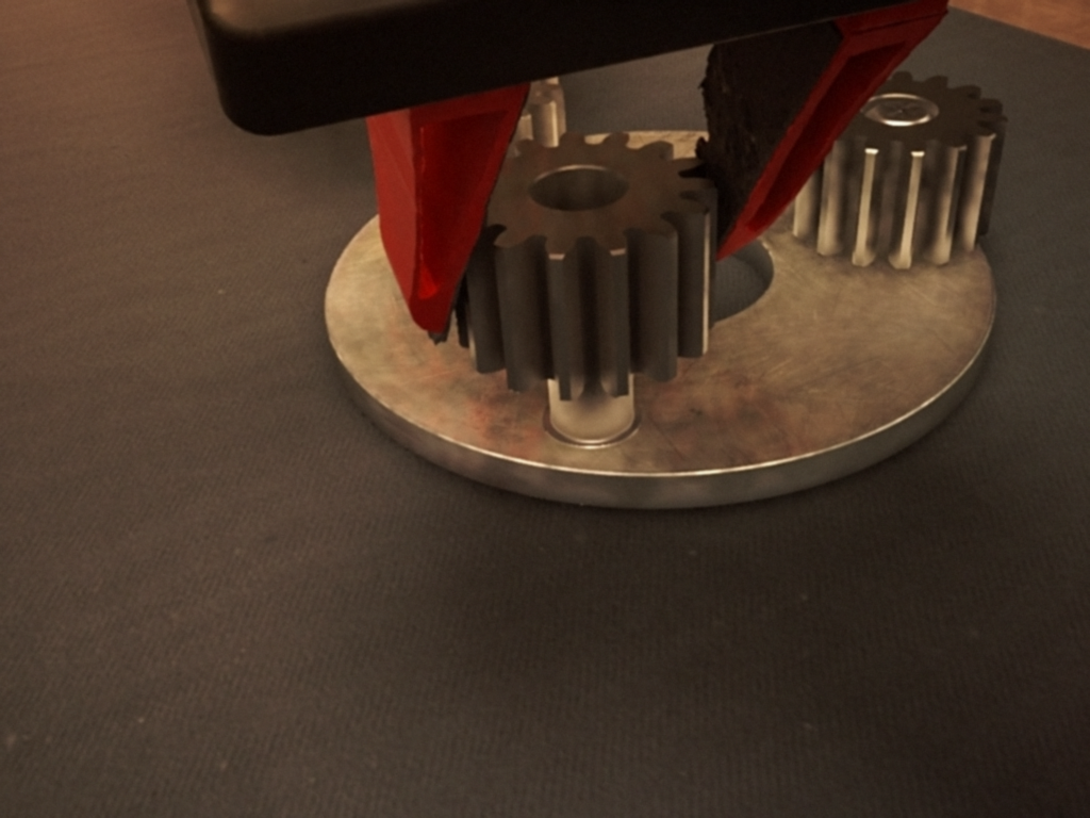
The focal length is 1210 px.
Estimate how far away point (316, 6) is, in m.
0.096
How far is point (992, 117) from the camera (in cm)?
24.3
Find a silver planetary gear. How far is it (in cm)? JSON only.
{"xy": [593, 283], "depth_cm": 17.9}
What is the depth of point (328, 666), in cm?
18.1
